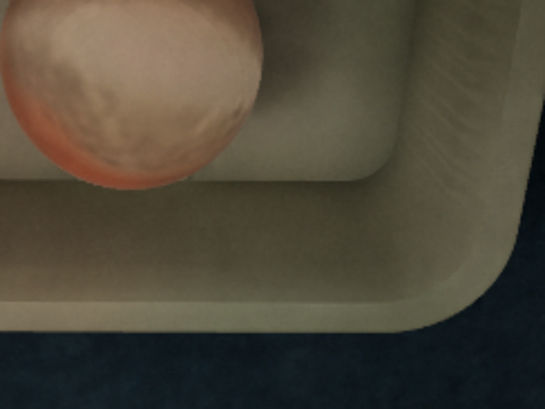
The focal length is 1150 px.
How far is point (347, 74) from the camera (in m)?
0.317
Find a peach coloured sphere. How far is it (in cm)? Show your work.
Location: (164, 39)
Endpoints: (0, 54), (263, 54)
Size in pixels = 263 - 0 = 263 px
Physical size ≈ 6.1 cm
Distance = focal length · physical size / size in pixels = 1150 · 6.1 / 263 = 26.7 cm
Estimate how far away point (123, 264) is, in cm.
31.0
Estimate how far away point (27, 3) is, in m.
0.260
